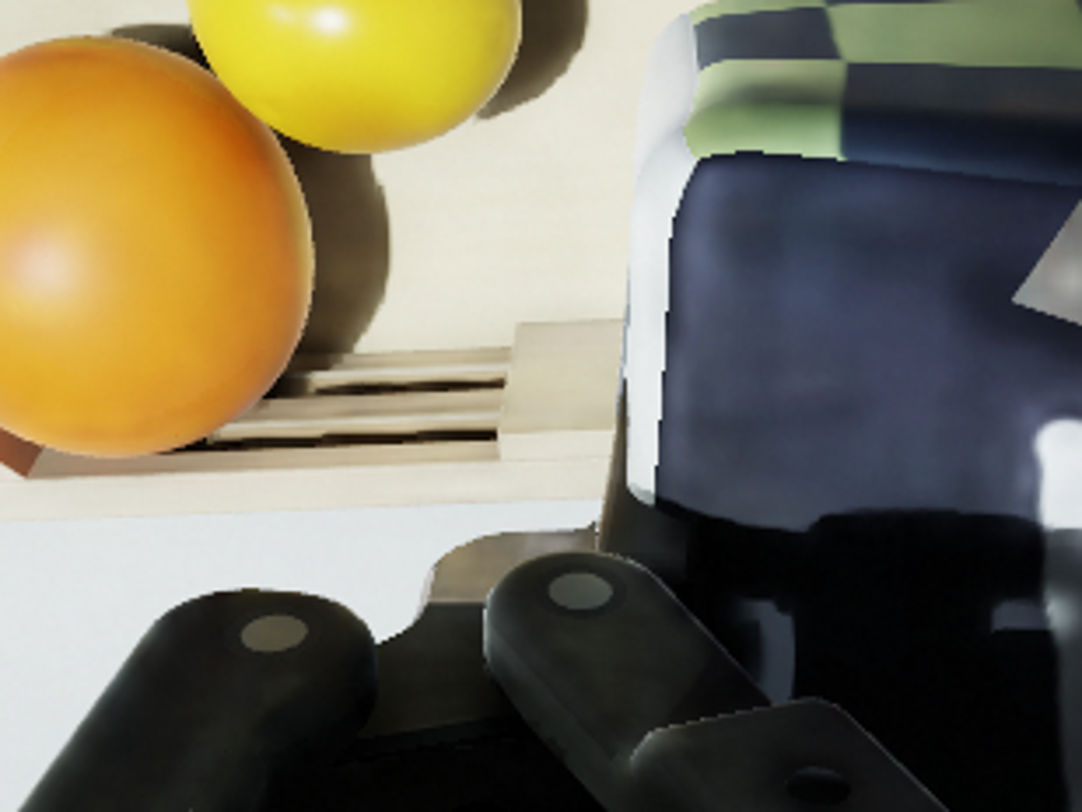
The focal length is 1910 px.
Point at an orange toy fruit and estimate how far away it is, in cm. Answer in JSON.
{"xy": [131, 302], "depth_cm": 31.0}
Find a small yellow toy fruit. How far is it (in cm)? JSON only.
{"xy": [386, 12], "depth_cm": 29.5}
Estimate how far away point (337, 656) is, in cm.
11.3
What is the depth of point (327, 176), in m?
0.37
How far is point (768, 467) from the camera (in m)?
0.13
